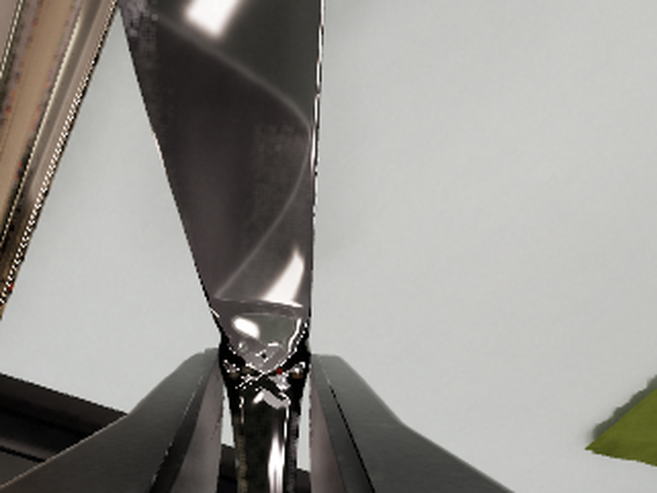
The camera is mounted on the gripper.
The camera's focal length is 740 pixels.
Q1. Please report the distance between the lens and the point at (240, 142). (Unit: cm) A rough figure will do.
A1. 8

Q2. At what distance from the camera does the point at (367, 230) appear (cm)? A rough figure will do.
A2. 22

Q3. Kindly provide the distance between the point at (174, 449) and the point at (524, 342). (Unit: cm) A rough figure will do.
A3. 21

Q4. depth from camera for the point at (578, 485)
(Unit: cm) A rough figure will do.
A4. 34

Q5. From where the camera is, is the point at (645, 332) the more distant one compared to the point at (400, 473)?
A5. Yes

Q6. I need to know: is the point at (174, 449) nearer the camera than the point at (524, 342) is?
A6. Yes

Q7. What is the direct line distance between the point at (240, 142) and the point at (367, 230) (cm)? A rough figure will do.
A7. 14

